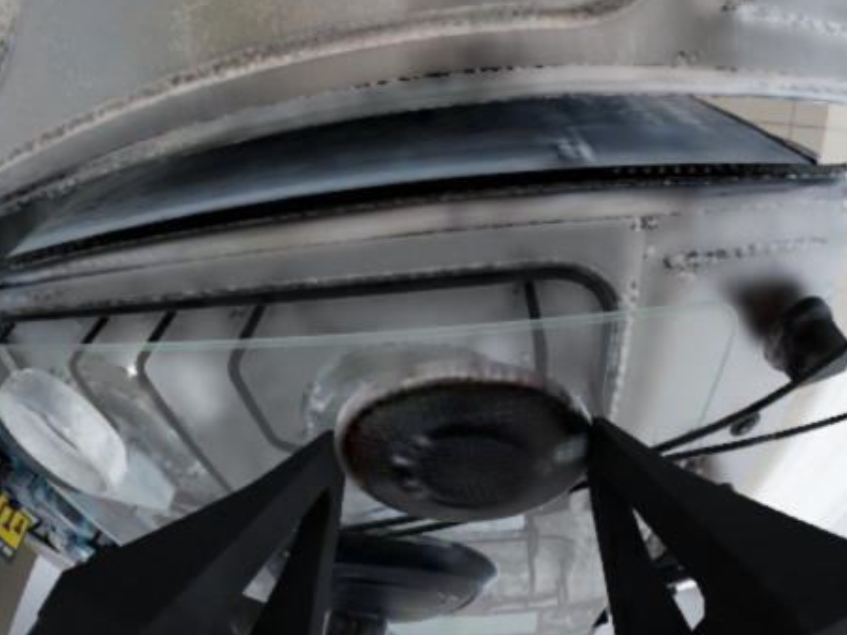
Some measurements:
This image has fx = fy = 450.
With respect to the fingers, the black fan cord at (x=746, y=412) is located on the right.
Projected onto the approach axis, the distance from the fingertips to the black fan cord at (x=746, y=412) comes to 16 mm.
